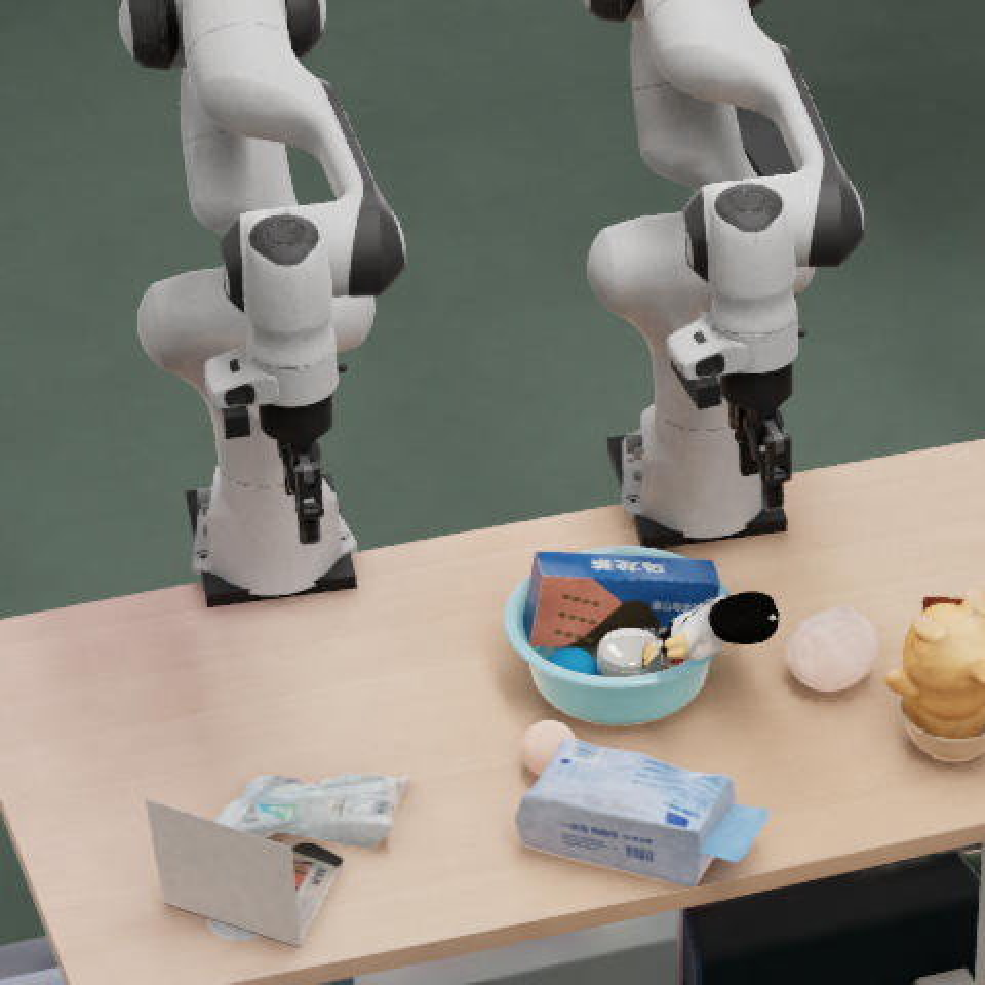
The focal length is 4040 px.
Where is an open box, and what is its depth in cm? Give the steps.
Position in the image: (212, 856)
Edge pixels: (153, 846), (323, 901)
Span in pixels = sqrt((323 - 153)**2 + (901 - 846)**2) = 179 px
Real span ~ 18.4 cm
Depth = focal length * real span / span in pixels = 4040 * 18.4 / 179 = 415.3 cm
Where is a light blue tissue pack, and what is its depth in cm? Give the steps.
Position in the image: (651, 795)
Edge pixels: (529, 788), (752, 841)
Span in pixels = sqrt((752 - 529)**2 + (841 - 788)**2) = 229 px
Real span ~ 23.6 cm
Depth = focal length * real span / span in pixels = 4040 * 23.6 / 229 = 416.3 cm
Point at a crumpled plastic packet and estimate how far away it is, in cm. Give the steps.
Position in the image: (269, 797)
Edge pixels: (230, 802), (393, 812)
Span in pixels = sqrt((393 - 230)**2 + (812 - 802)**2) = 163 px
Real span ~ 17.4 cm
Depth = focal length * real span / span in pixels = 4040 * 17.4 / 163 = 431.3 cm
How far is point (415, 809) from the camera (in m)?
4.264
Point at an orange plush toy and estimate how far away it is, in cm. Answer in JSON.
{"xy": [963, 635], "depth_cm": 421.7}
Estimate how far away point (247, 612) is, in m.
4.539
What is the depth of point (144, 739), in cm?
435.9
